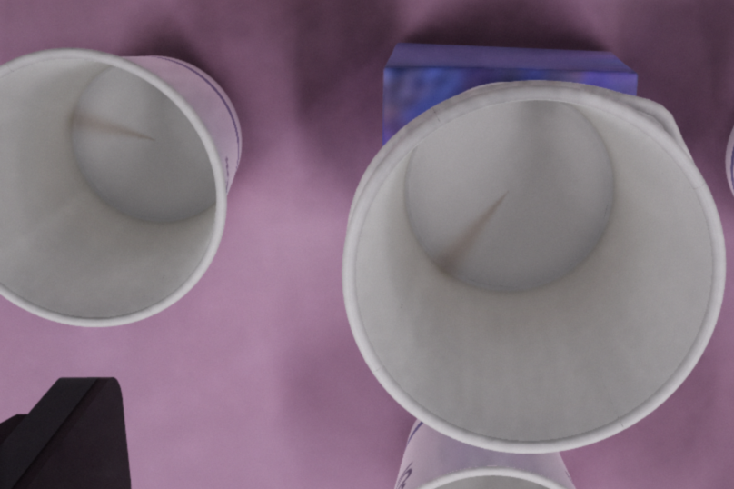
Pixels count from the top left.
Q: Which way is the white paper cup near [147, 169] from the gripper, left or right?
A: left
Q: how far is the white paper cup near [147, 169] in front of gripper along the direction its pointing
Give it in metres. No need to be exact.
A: 0.22
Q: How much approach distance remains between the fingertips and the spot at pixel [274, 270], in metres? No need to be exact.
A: 0.22
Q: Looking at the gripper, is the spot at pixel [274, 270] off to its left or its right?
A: left
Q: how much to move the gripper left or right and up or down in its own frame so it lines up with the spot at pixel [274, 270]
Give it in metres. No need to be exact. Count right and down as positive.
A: -0.06, 0.04
